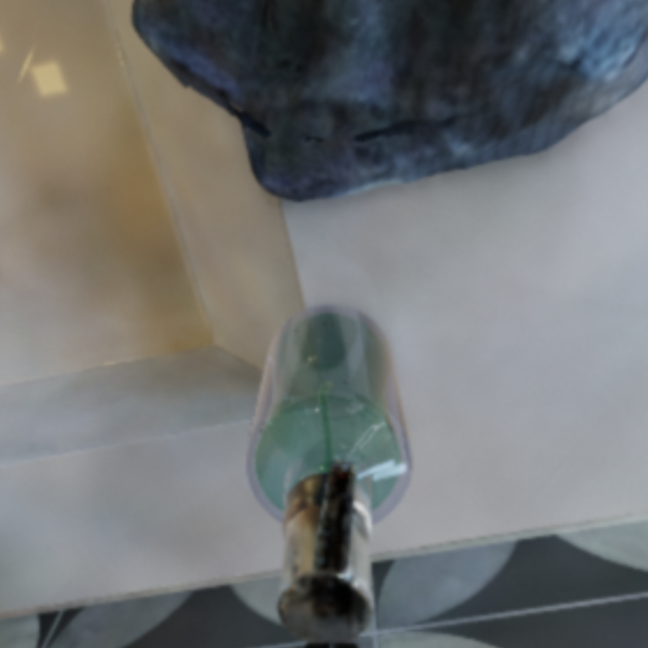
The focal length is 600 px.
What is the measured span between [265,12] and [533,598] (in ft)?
1.073

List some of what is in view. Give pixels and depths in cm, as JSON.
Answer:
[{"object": "pump bottle", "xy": [303, 430], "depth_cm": 22.6}]

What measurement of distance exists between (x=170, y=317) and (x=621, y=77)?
335mm

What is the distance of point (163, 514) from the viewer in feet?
1.258

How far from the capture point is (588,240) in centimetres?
32.3

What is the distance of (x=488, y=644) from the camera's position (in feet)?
1.019

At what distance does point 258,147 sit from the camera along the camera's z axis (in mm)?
297

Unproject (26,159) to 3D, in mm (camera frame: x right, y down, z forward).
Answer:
(-203, -108, 436)

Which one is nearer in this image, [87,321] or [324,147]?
[324,147]

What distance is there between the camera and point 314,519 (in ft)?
0.603

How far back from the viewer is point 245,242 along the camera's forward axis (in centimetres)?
36.8

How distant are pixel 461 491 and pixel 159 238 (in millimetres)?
277

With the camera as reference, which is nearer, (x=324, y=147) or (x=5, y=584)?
(x=324, y=147)

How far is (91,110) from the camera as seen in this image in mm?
424

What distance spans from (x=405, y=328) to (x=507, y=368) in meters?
0.065

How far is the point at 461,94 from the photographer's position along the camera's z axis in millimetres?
262

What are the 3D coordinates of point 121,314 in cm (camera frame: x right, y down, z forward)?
(-15.6, -0.4, 47.2)

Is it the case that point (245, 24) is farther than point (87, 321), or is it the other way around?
point (87, 321)
